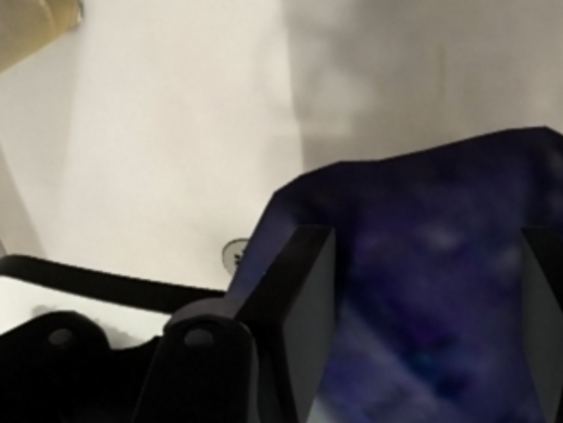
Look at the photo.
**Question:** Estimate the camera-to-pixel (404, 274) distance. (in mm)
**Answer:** Close to 91 mm.

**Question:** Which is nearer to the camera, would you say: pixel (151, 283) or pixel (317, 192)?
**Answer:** Pixel (317, 192) is the nearer one.

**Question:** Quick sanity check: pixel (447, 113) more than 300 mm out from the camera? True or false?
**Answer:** True

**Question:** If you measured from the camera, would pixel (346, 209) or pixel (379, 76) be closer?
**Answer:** Going with pixel (346, 209).

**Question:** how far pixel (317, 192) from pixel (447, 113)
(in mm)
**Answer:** About 522 mm apart.

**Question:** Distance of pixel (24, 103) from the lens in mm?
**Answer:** Roughly 755 mm.

